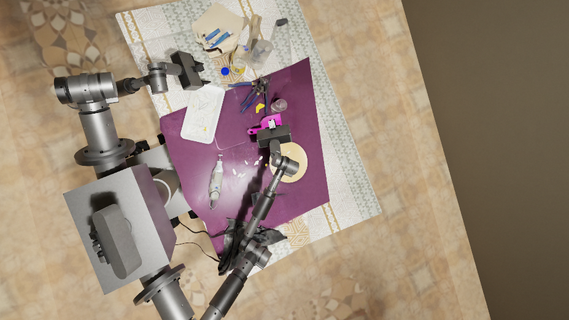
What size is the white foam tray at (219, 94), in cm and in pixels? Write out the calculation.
Actual size ~ 28.7 cm
Edge pixels: (195, 141), (210, 84)
Size in the image = sqrt((210 - 195)**2 + (141 - 84)**2) = 59 px
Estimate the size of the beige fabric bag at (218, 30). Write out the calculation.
Actual size ~ 24.3 cm
Edge pixels: (202, 14), (235, 48)
Size in the image = sqrt((235 - 202)**2 + (48 - 14)**2) = 47 px
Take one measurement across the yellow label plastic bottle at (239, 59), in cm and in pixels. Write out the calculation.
Actual size ~ 13.9 cm
Edge pixels: (236, 73), (244, 45)
Size in the image = sqrt((244 - 236)**2 + (73 - 45)**2) = 29 px
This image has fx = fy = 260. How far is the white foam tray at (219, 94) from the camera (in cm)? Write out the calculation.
Distance = focal length * actual size / size in the image = 260 * 28.7 / 59 = 126.5 cm
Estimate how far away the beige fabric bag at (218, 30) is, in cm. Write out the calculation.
Distance = focal length * actual size / size in the image = 260 * 24.3 / 47 = 134.4 cm
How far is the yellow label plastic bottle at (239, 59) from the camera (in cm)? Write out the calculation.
Distance = focal length * actual size / size in the image = 260 * 13.9 / 29 = 124.6 cm
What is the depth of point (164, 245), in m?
0.744
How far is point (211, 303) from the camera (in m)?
0.859
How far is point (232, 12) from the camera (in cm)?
131.7
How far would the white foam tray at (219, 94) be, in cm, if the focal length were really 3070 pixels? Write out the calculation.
Distance = focal length * actual size / size in the image = 3070 * 28.7 / 59 = 1493.4 cm
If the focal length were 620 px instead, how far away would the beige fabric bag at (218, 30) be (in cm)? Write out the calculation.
Distance = focal length * actual size / size in the image = 620 * 24.3 / 47 = 320.6 cm
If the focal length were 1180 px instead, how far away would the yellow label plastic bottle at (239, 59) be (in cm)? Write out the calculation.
Distance = focal length * actual size / size in the image = 1180 * 13.9 / 29 = 565.6 cm
